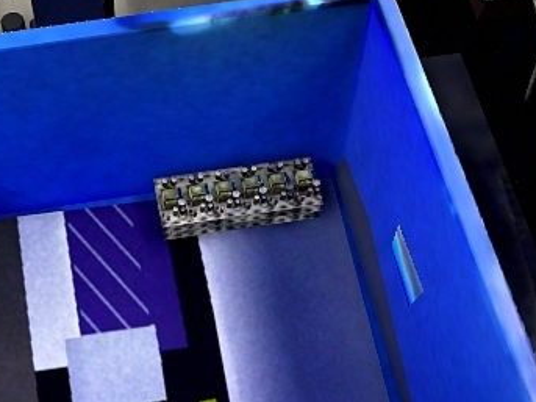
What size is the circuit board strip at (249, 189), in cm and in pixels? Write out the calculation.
Physical size: about 20.1 cm
Opposite edges: (158, 203), (318, 179)
Size in pixels = sqrt((318 - 158)^2 + (203 - 179)^2) = 162 px
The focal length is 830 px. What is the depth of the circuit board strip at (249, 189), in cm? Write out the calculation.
Distance from the camera = focal length * physical size / size in pixels = 830 * 20.1 / 162 = 103.0 cm
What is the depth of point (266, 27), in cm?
81.7
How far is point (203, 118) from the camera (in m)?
0.943
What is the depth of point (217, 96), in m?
0.909
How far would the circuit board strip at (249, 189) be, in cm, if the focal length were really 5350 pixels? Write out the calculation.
Distance from the camera = focal length * physical size / size in pixels = 5350 * 20.1 / 162 = 663.8 cm
